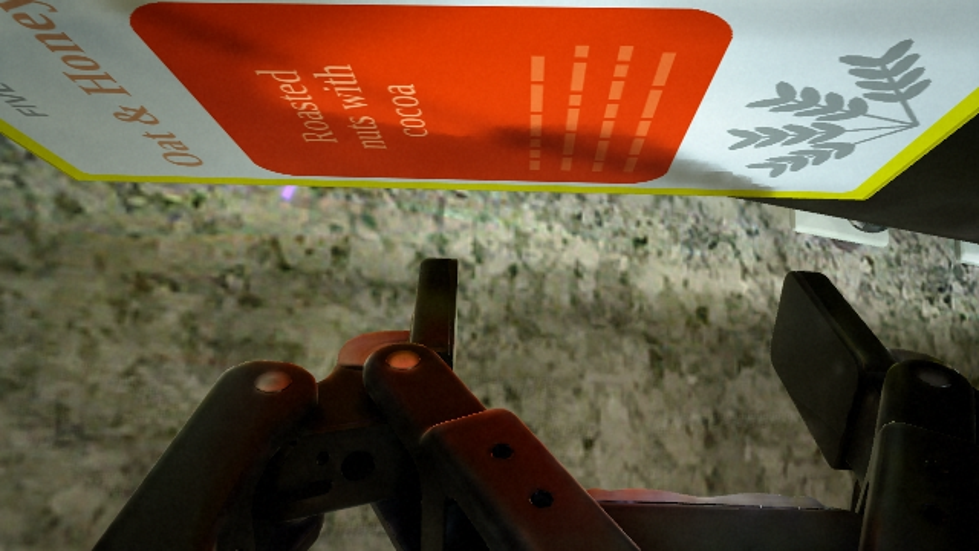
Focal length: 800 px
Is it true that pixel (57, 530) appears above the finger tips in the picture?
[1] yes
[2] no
2
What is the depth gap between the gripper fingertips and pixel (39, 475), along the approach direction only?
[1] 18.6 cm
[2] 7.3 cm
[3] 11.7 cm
2
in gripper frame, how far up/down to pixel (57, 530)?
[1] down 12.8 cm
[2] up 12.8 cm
1
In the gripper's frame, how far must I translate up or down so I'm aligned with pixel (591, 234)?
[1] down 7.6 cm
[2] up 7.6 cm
1
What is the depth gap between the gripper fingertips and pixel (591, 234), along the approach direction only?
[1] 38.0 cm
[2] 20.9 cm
2
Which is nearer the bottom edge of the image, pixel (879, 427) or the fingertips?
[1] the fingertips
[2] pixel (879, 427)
2
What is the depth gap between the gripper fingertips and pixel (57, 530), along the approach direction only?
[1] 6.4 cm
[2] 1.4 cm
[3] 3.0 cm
1
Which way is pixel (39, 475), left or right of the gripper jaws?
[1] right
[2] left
2
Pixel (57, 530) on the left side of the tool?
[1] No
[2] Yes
2
